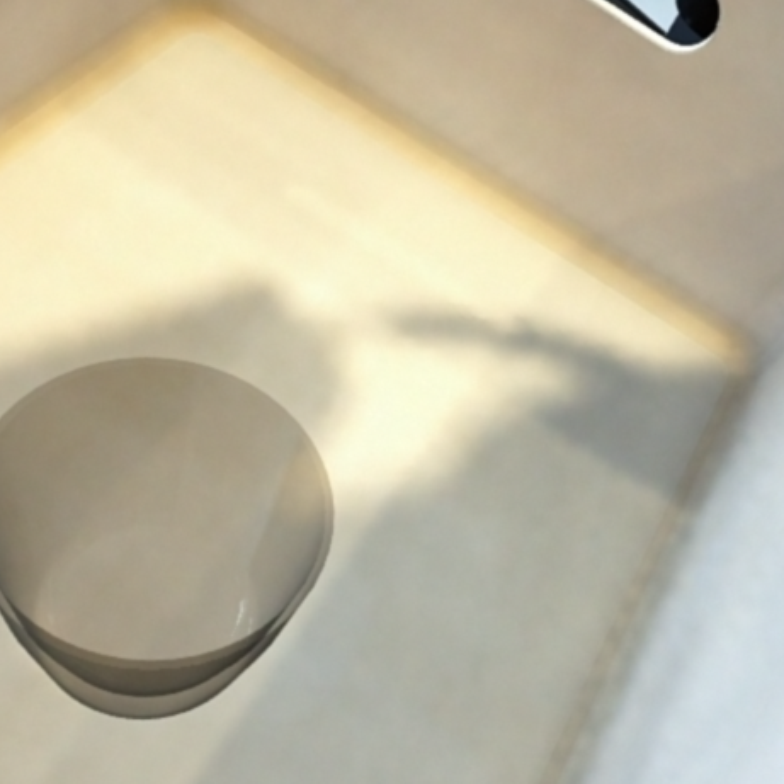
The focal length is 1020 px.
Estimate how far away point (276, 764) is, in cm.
28.1
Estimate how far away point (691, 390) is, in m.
0.40
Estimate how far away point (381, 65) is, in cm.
38.9
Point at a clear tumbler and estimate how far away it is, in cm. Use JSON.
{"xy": [160, 582], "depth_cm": 27.9}
